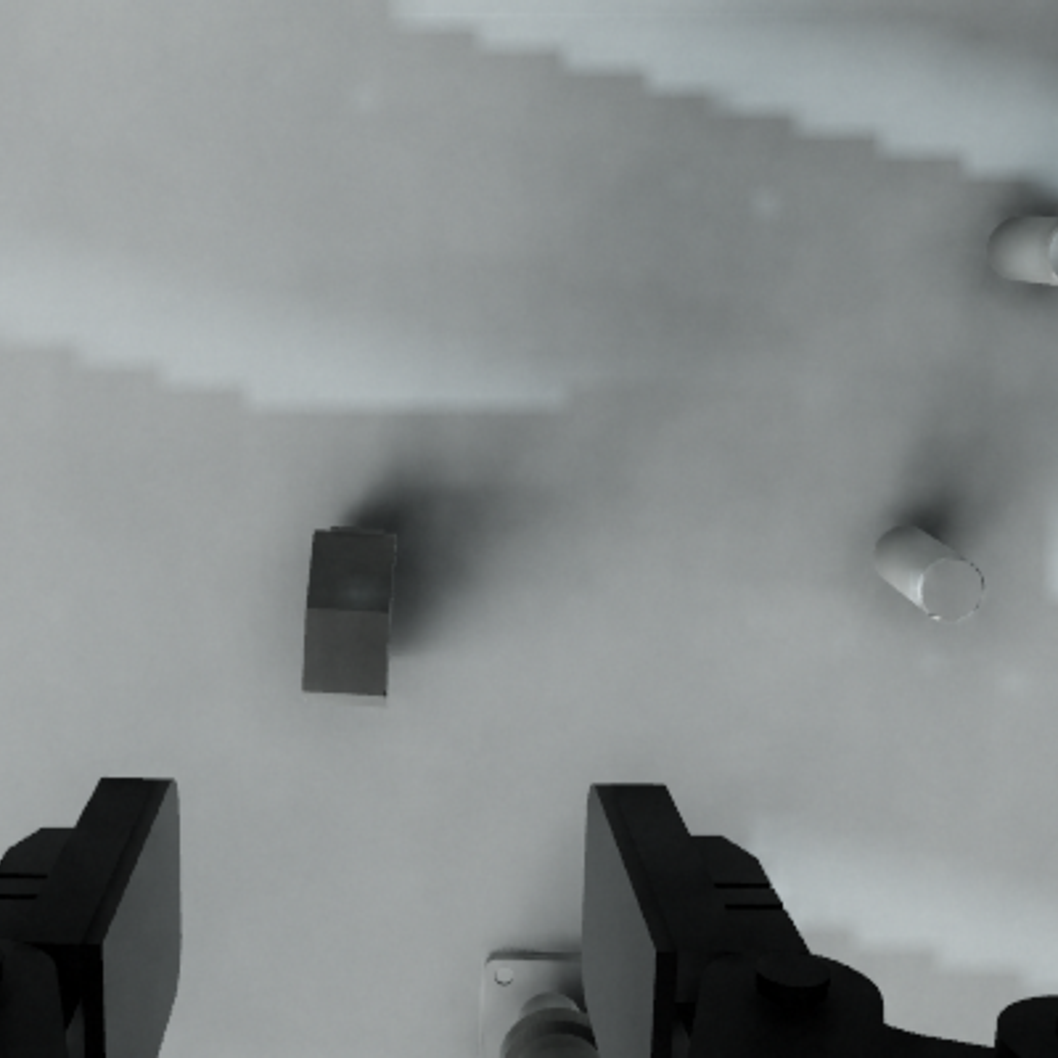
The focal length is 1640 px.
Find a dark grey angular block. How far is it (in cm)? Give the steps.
Position in the image: (361, 614)
Edges: (343, 706), (353, 526)
Size in pixels = √((353 − 343)² + (706 − 526)²) = 180 px
True size ≈ 2.2 cm
Distance from the camera = focal length × true size ÷ size in pixels = 1640 × 2.2 ÷ 180 = 20.0 cm
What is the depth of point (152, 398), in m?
0.204
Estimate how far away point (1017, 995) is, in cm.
21.7
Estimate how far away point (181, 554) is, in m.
0.208
